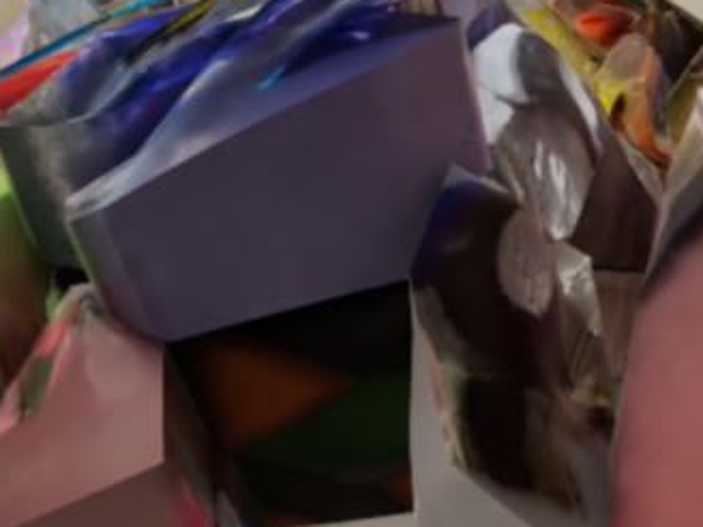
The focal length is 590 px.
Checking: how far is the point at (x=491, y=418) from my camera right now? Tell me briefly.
Estimated at 0.135 m.
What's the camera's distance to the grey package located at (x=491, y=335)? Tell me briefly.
Approximately 0.144 m.
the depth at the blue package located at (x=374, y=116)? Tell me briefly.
0.156 m or so.
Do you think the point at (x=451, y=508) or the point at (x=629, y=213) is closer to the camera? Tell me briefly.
The point at (x=451, y=508) sits closer.
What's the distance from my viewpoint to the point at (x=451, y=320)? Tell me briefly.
0.142 m from the camera.
